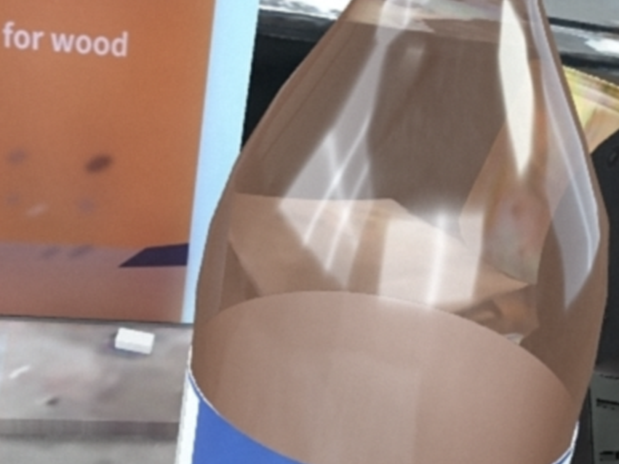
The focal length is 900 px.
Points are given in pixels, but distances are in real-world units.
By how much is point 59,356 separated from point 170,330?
0.208 ft

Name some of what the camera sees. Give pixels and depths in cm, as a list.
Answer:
- brown plastic bottle (418, 162): 12.4 cm

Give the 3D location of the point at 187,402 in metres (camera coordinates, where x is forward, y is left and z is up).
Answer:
(0.153, 0.021, -0.029)

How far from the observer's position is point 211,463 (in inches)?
5.68

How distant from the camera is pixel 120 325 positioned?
18.93 inches

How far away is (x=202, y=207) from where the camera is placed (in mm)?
461

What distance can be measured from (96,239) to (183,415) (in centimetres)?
31.4

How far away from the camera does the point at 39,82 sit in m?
0.42

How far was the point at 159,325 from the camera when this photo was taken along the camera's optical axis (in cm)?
48.5

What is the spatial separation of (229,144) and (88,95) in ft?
0.24

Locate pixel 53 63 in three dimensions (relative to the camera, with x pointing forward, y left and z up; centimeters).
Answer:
(41.5, 12.0, 7.9)

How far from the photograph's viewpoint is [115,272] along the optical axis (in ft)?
1.53

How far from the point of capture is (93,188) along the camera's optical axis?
0.45m

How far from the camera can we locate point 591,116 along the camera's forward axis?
54.3 centimetres

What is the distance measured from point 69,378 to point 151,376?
0.04 m
